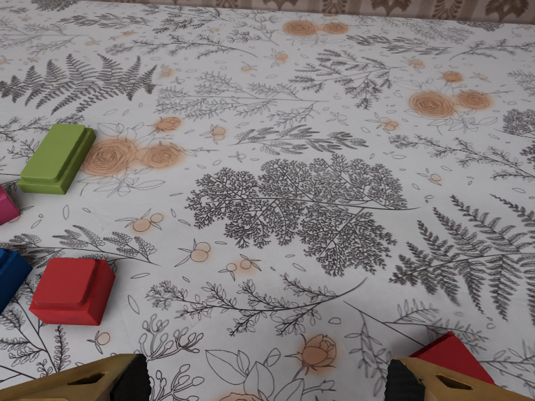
Operator: Which is the shorter reach from the fingertips, the surface at (127,185) or the surface at (307,303)?
Robot: The surface at (307,303)
Operator: The surface at (5,95), relative to the gripper: left side or right side?
Robot: Left
Operator: Given the wrist camera frame, should the end effector be moved up or down to point directly at the surface at (5,95)?
Robot: Up
